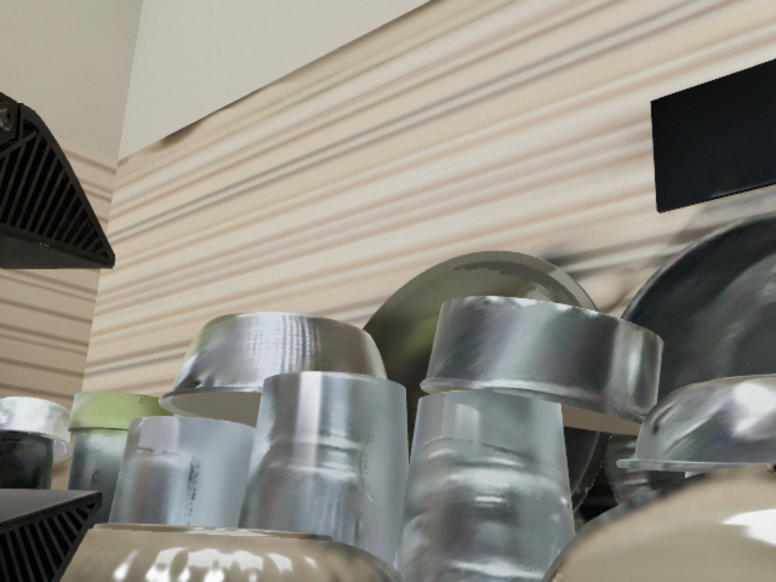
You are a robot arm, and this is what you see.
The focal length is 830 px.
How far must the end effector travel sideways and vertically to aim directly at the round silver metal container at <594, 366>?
16.3 centimeters right, 0.6 centimeters up

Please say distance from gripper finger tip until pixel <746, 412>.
31.1 centimeters

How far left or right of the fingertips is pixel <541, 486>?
13.5 centimeters right

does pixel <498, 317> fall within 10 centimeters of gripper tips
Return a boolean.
false

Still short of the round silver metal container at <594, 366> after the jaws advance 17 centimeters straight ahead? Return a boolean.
true

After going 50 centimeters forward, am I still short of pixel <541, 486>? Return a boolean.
false

